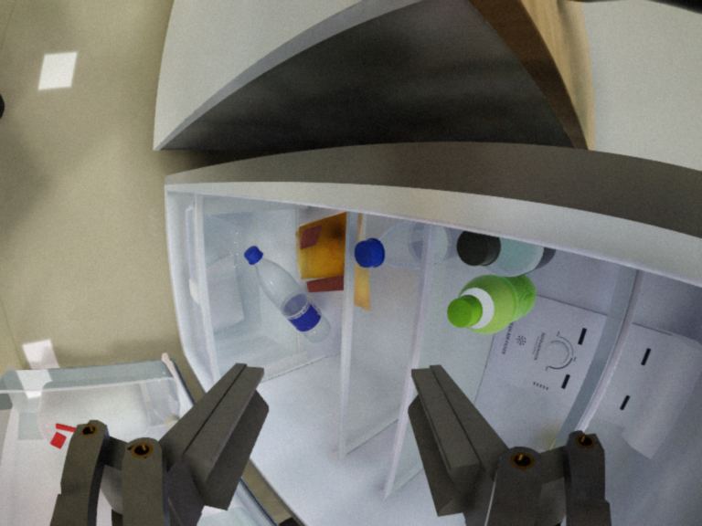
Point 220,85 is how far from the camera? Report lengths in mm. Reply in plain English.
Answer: The range from the camera to point 220,85 is 233 millimetres.
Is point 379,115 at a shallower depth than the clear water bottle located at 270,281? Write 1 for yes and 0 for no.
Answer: 1
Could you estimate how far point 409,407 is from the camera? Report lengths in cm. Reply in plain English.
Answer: Looking through the camera, point 409,407 is about 11.4 centimetres away.
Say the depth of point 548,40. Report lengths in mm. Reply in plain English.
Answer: The z-distance from the camera to point 548,40 is 111 millimetres.
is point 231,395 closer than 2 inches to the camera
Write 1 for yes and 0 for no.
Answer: 0
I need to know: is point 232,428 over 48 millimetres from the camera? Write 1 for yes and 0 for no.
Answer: 1
